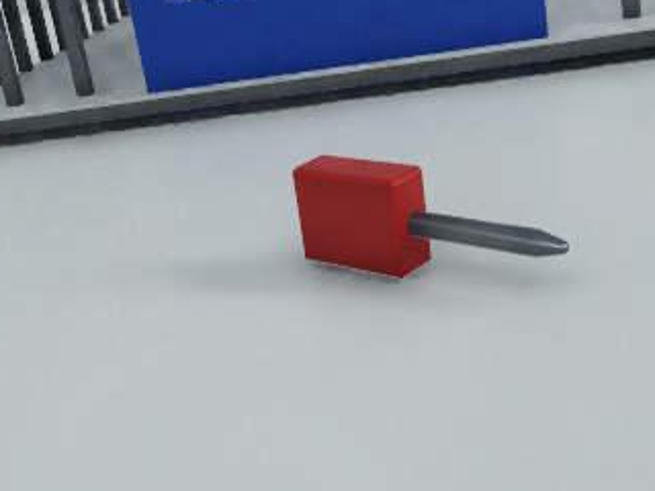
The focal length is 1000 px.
<question>Please report the distance between the lens and the grey wire basket at pixel column 136, row 60. Round it. Spell it out.</question>
<answer>Thirty-two centimetres</answer>
<question>What's the camera depth reading for the linchpin at pixel column 338, row 217? Round it. Spell it out.</question>
<answer>Fourteen centimetres</answer>
<question>Please report the distance between the lens and point column 279, row 84. Round it. Spell it out.</question>
<answer>Twenty-five centimetres</answer>
<question>Find the distance between the linchpin at pixel column 338, row 217 and point column 594, row 127. Round it. Spell it out.</question>
<answer>Eight centimetres</answer>
<question>Report the depth value at point column 594, row 23. Round it. Spell it out.</question>
<answer>Twenty-five centimetres</answer>
<question>Is point column 594, row 127 less than 9.3 centimetres away from where the picture was taken?</question>
<answer>No</answer>
<question>What's the range from the camera to point column 494, row 150? Round it. Spell it out.</question>
<answer>Nineteen centimetres</answer>
<question>distance from camera to point column 185, row 117? Round it. Spell it out.</question>
<answer>Twenty-seven centimetres</answer>
